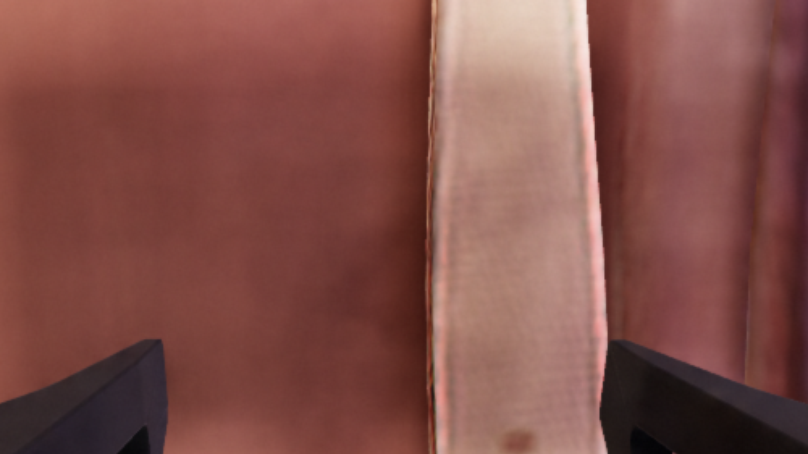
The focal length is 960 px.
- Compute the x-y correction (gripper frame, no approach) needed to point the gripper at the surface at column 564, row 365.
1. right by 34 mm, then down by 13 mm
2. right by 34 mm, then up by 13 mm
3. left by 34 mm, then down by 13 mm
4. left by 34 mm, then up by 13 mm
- 1.
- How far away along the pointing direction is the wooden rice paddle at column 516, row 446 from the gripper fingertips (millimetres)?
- 18 mm
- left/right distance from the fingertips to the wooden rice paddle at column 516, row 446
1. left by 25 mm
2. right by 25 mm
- 2.
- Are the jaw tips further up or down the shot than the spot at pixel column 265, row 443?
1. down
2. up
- 2.
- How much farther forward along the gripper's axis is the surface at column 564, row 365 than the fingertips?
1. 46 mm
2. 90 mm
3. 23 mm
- 3.
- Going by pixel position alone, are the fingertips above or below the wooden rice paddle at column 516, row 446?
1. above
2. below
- 1.
